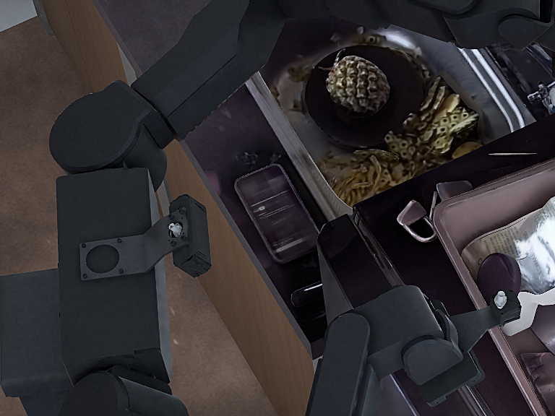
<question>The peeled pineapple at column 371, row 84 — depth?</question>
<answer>2.71 m</answer>
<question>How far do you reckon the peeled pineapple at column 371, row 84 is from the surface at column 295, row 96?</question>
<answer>0.17 m</answer>
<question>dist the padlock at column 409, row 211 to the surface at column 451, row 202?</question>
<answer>0.11 m</answer>
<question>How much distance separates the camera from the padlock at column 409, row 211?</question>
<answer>2.12 m</answer>
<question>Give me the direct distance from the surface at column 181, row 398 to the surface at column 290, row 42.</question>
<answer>0.90 m</answer>
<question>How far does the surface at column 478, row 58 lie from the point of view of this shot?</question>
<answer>2.64 m</answer>
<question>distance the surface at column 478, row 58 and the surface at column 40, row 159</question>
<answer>1.40 m</answer>
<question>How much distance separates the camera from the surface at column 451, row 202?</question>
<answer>2.02 m</answer>
